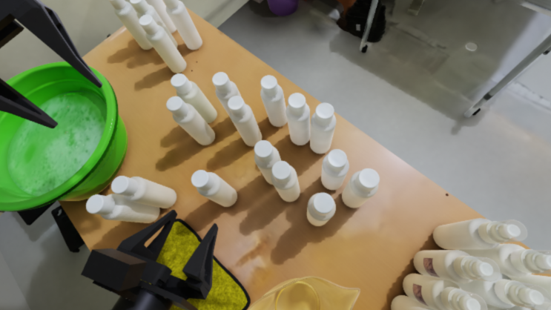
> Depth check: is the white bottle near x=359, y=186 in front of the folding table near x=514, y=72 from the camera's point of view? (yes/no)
Yes
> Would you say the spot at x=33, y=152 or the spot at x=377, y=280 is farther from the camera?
spot at x=33, y=152
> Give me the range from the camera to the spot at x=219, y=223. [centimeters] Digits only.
45.2
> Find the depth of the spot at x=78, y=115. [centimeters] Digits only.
49.1
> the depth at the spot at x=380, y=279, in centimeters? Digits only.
39.3
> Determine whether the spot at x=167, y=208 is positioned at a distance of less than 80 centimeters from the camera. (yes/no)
Yes
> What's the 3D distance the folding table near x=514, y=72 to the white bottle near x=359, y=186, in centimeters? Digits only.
104.0
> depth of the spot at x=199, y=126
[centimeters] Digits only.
44.3
